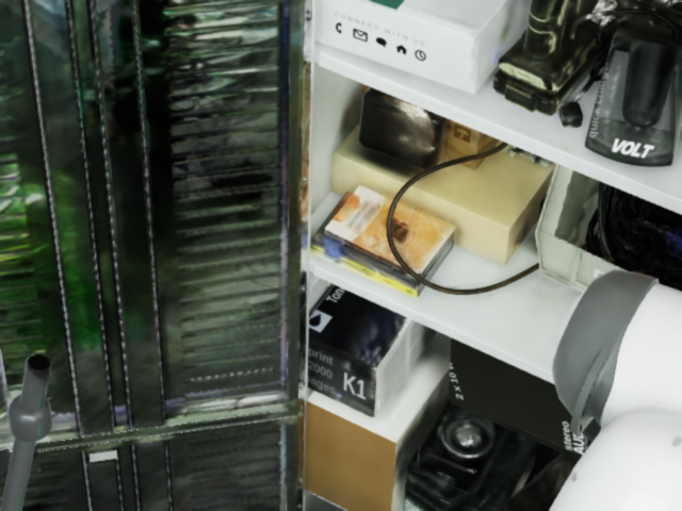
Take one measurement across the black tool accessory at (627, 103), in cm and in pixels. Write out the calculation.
Real size ≈ 13.2 cm
Edges: (606, 158), (655, 35)
Size in pixels = √((655 - 606)² + (158 - 35)²) = 132 px
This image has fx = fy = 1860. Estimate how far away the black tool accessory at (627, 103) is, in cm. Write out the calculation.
Distance from the camera = focal length · real size / size in pixels = 1860 · 13.2 / 132 = 186.0 cm
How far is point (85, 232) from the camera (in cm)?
195.0
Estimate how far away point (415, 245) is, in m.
2.09
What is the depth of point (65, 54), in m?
1.77
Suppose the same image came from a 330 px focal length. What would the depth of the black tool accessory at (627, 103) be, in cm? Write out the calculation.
Distance from the camera = focal length · real size / size in pixels = 330 · 13.2 / 132 = 33.0 cm
